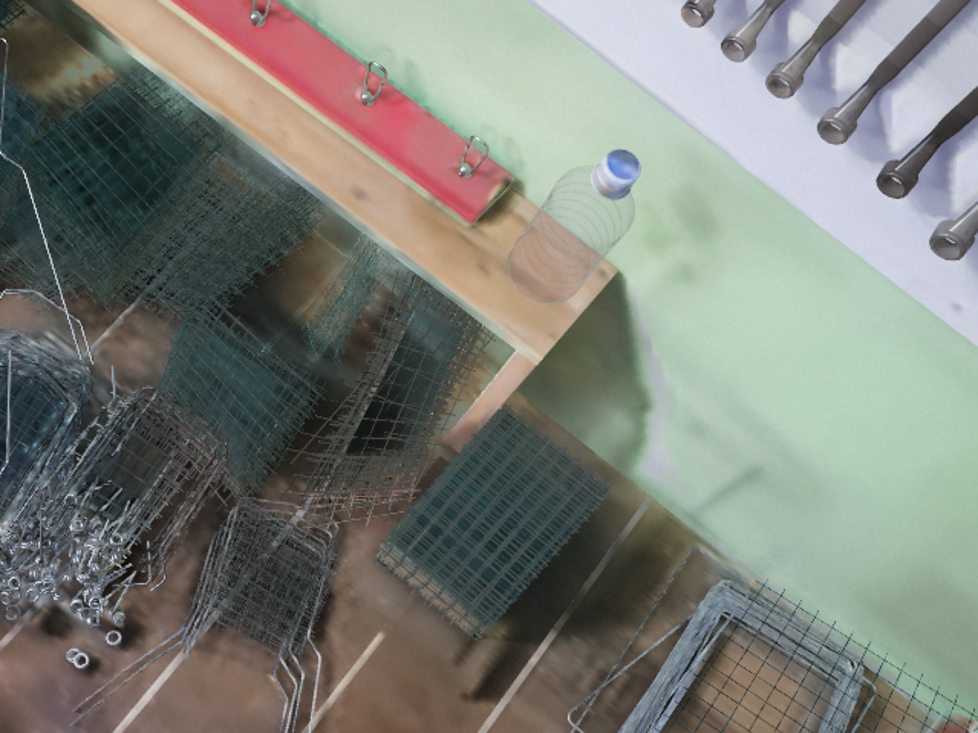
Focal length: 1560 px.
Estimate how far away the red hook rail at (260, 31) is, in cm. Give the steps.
Physical size ≈ 4.6 cm
Endpoints: (239, 60), (281, 4)
Apparent size = √((281 − 239)² + (60 − 4)²) = 70 px
Distance = focal length × physical size / apparent size = 1560 × 4.6 / 70 = 102.5 cm
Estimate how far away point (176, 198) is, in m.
1.045
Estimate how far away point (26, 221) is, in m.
1.062
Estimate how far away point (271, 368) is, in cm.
104.1
